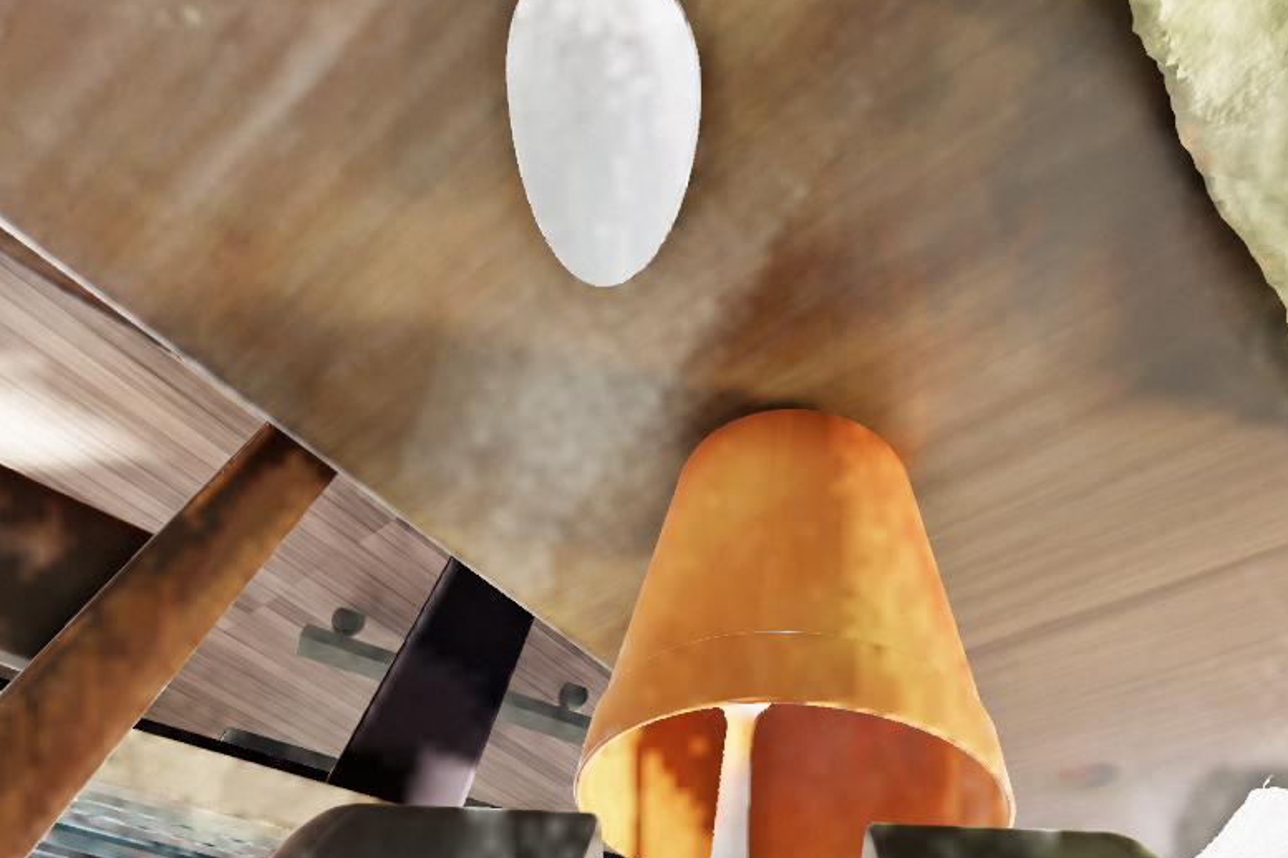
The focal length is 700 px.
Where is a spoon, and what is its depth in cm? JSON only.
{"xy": [625, 27], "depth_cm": 12.2}
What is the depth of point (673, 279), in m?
0.154
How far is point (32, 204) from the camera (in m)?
0.153
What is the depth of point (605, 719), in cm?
11.6
